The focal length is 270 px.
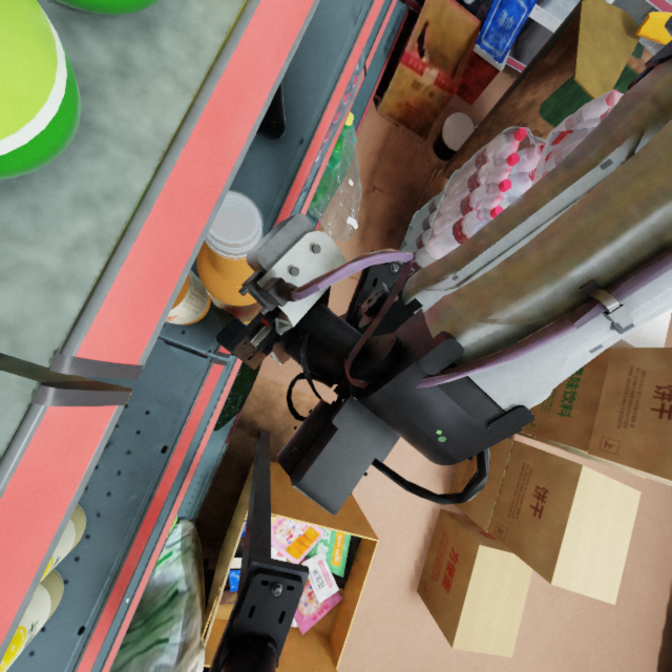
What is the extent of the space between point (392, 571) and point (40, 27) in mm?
1806

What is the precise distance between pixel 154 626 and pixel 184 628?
8.2 centimetres

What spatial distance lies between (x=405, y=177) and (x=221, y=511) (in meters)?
1.858

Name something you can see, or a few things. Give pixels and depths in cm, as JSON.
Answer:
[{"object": "snack packet", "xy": [327, 587], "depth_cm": 94.2}]

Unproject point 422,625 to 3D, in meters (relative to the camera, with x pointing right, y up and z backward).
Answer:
(0.437, -1.459, -1.354)

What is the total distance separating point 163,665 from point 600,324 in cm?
111.4

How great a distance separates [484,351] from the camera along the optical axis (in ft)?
0.406

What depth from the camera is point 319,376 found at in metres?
0.223

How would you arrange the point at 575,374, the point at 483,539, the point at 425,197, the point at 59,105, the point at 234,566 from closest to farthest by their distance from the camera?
the point at 59,105
the point at 234,566
the point at 575,374
the point at 483,539
the point at 425,197

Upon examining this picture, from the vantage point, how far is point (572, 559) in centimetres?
92.6

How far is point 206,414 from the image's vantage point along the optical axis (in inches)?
24.62

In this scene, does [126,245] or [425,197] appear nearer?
[126,245]

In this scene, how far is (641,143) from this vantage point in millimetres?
144

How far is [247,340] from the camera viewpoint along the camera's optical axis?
20.1 cm

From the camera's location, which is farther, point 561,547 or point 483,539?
point 483,539

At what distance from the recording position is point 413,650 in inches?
52.55

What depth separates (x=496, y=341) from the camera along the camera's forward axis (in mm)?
121

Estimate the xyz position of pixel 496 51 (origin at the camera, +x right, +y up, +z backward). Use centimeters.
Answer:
(80.0, 142.0, -134.2)
